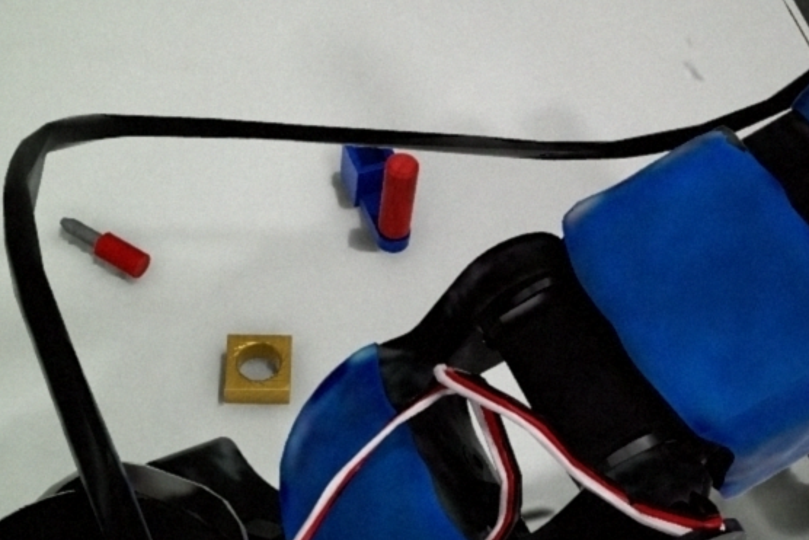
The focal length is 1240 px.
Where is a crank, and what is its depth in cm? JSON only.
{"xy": [383, 195], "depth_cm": 44.4}
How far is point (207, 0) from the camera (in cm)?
53.5
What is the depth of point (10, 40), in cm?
50.7
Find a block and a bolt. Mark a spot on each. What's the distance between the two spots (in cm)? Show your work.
Block: at (274, 392), depth: about 41.4 cm
Bolt: at (121, 261), depth: about 43.8 cm
Difference across the image: about 7.2 cm
Depth difference = 43.8 - 41.4 = 2.4 cm
Distance = sqrt(difference across the image^2 + depth difference^2) = sqrt(7.2^2 + 2.4^2) = 7.6 cm
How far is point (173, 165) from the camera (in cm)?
47.8
